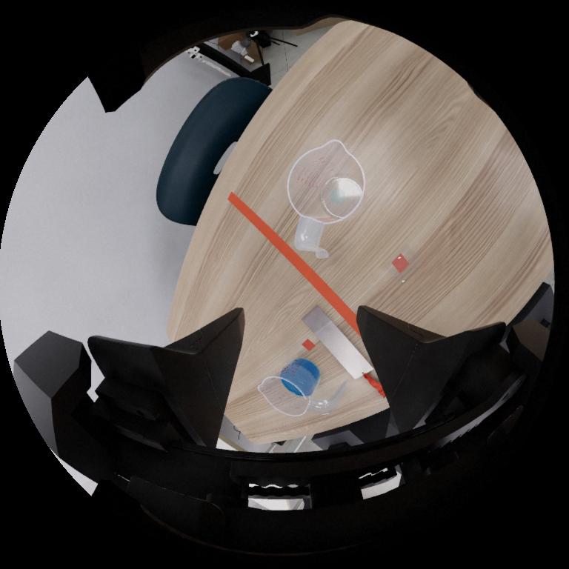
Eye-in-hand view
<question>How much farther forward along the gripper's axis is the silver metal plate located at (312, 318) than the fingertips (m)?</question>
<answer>0.197m forward.</answer>
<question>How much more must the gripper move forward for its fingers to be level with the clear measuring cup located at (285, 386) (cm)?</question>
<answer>Approximately 17.2cm.</answer>
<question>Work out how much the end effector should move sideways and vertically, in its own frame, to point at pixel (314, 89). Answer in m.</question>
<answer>It's 0.049m right and 0.304m up in the gripper's frame.</answer>
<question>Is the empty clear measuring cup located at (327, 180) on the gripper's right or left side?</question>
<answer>Looks like right.</answer>
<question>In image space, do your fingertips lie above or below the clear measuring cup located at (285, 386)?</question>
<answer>In the image, the fingertips are above the clear measuring cup located at (285, 386).</answer>
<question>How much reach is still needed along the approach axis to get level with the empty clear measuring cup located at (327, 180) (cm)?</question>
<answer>I'd say 20.5cm.</answer>
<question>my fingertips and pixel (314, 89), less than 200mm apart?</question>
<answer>no</answer>
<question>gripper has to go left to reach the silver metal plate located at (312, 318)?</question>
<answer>no</answer>
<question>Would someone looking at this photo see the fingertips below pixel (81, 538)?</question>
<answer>No.</answer>
